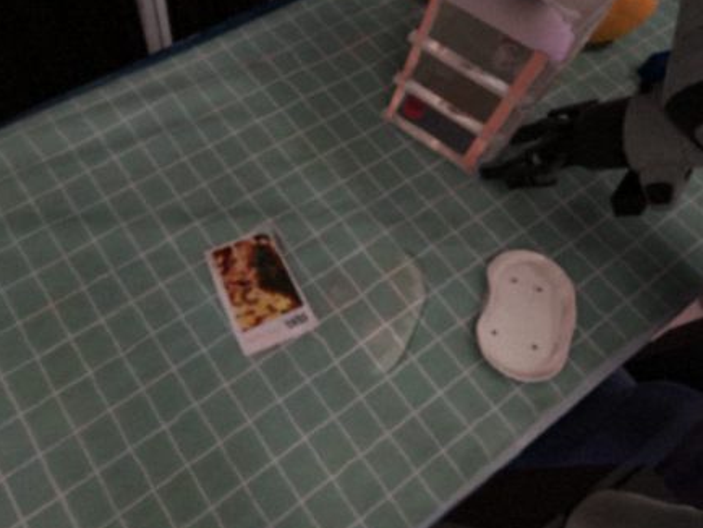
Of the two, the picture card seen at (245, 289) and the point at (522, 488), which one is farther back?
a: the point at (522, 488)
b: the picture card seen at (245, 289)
a
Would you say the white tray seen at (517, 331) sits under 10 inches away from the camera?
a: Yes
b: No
b
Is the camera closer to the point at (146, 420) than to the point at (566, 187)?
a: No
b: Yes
b
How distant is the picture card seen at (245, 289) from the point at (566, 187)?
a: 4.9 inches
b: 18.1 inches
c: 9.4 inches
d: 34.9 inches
b
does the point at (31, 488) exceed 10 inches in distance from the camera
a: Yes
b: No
a
